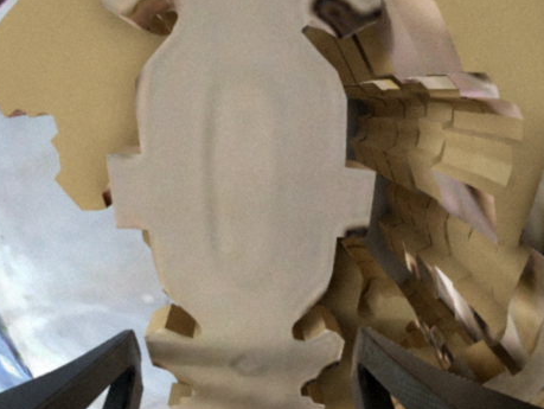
Question: Distance from the notched strip near 384,145 to the point at 168,250 (cm)?
Answer: About 8.7 cm.

Question: Would the point at 312,356 be more than 21 cm from the camera in this shot? (yes/no)
Answer: no

Question: Verify: the notched strip near 384,145 has smaller depth from the camera than the point at 322,321. (yes/no)
Answer: no

Question: what's the real distance the point at 217,145 to the point at 405,82
Answer in cm.
Answer: Best guess: 6.1 cm.

Question: Tell me how far into the scene the point at 168,250 sits, measured from the camera. Answer in cm.
Answer: 6.9 cm.

Question: Guess how far the point at 217,145 is from the lens. Answer in cm.
Answer: Roughly 6.2 cm.

Question: Quick check: how far is the point at 312,356 from the point at 485,68 (cm)?
Answer: Around 9.2 cm.

Question: What's the depth of the point at 405,82 in this frame (cm)?
Answer: It's roughly 8.0 cm from the lens.

